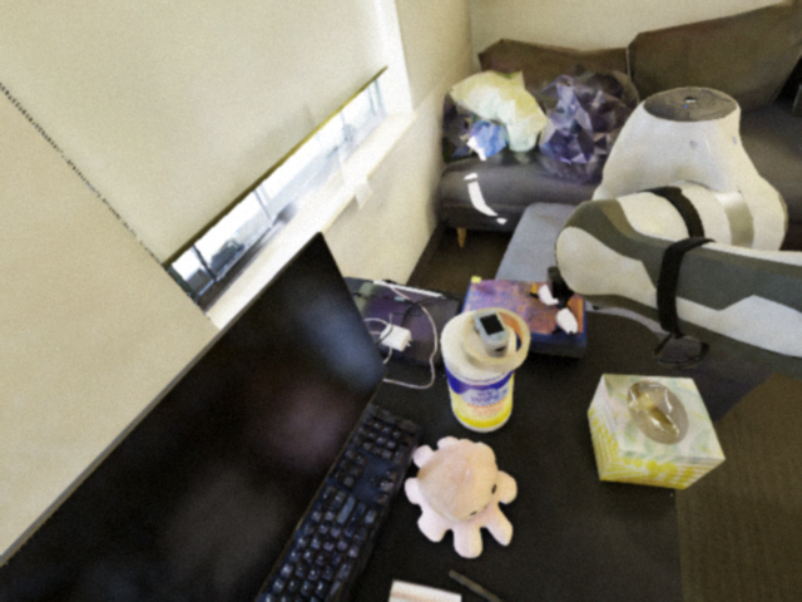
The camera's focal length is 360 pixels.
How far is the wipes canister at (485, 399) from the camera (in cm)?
61.0
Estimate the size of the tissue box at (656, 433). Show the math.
True size ≈ 16.2 cm
Edges: (654, 485), (659, 376)
Apparent size = sqrt((659 - 654)^2 + (485 - 376)^2) = 109 px
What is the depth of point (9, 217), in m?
0.499
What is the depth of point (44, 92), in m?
0.547
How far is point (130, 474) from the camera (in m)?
0.301
